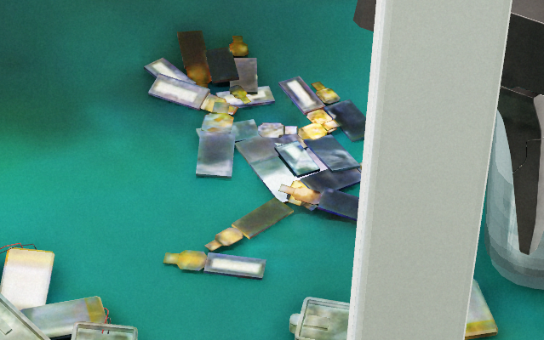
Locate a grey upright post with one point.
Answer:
(435, 196)

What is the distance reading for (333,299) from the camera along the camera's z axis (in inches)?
34.78

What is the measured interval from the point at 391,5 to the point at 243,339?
11.61 inches

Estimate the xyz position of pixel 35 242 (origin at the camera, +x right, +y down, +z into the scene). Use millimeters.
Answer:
(-104, 32, 904)

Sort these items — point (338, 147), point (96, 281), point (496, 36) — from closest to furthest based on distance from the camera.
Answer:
point (496, 36) < point (96, 281) < point (338, 147)

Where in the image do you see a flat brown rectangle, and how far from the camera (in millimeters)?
(265, 218), 918 millimeters

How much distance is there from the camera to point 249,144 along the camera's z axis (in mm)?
957

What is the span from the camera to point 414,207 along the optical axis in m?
0.648

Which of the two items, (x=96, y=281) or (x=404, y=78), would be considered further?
(x=96, y=281)

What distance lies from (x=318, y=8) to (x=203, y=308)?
22.4 centimetres

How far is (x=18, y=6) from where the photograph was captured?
1034 millimetres

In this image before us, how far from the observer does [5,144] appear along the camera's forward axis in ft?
3.127

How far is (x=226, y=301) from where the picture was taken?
2.888 ft

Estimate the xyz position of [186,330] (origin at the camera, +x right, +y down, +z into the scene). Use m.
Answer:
(-0.036, 0.067, 0.866)

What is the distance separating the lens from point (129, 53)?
1.008 metres

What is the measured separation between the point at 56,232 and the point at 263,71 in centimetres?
15.0

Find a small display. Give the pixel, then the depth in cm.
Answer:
[289, 156], 94.7 cm

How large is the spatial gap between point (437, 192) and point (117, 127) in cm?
34.6

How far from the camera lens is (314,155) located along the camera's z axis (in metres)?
0.951
